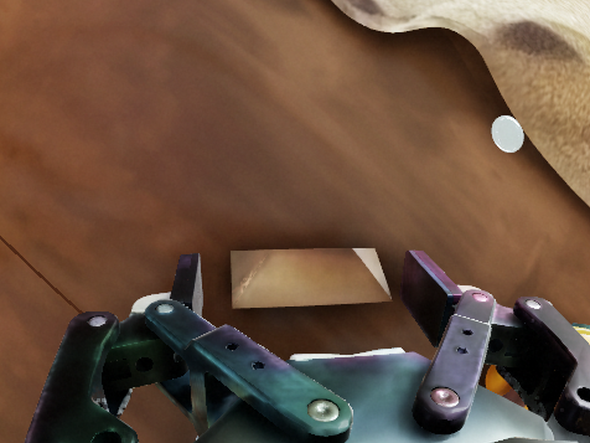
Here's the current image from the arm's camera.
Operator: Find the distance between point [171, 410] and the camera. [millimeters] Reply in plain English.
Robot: From the lens, point [171, 410] is about 175 mm away.
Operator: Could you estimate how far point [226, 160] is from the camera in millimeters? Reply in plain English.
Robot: From the viewpoint of this photo, point [226, 160] is 186 mm away.
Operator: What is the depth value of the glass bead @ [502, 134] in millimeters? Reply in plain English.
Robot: The glass bead @ [502, 134] sits 196 mm from the camera.
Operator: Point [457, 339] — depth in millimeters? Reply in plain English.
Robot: The z-distance from the camera to point [457, 339] is 99 mm.
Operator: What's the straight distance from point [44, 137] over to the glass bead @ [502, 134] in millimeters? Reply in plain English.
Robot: A straight line from point [44, 137] to the glass bead @ [502, 134] would be 217 mm long.
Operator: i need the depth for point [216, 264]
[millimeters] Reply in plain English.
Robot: Looking through the camera, point [216, 264] is about 182 mm away.
